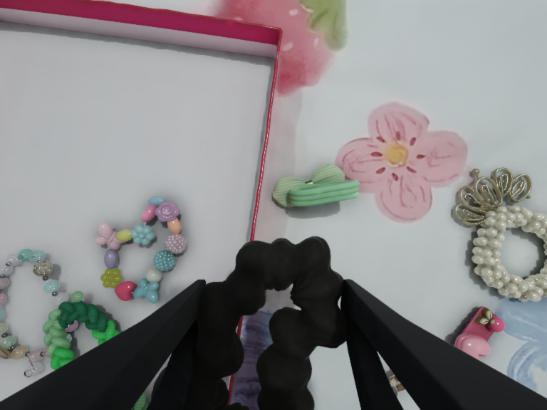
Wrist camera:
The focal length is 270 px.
The estimated depth of the translucent bead bracelet located at [34, 256] from the camera is 170 millimetres.
For the spot at [296, 355] versus the colorful bead bracelet located at [166, 211], closer to the camera is the spot at [296, 355].
Seen from the camera, the pink hair clip located at [479, 319] lies at a depth of 172 millimetres.
From the viewpoint of this photo, the spot at [509, 52] is 183 millimetres away.
